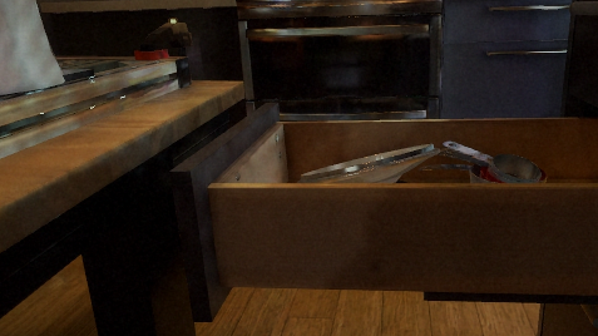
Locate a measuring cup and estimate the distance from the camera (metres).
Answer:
(514,167), 0.556 metres

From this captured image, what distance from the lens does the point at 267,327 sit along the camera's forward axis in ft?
4.402

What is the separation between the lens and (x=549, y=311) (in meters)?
0.699

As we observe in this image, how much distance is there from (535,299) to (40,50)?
499 mm

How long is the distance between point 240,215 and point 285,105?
4.549 feet

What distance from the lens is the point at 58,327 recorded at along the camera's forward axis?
4.725ft

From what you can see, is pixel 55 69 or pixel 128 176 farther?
pixel 55 69

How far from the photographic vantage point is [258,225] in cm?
44.5

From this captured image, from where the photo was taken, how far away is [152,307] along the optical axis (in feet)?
1.480

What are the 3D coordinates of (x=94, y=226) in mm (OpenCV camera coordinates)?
(-159, 46, 391)

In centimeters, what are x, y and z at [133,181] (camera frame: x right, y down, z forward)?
(-13.7, 1.1, 41.3)

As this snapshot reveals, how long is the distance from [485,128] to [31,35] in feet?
1.717

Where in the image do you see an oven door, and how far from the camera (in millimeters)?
[350,62], 1706 millimeters

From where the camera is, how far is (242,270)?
464 mm

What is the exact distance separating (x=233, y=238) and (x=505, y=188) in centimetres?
25.3

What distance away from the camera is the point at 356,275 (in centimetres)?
44.2

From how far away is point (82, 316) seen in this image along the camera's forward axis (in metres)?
1.482

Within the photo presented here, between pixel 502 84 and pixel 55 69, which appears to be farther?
pixel 502 84
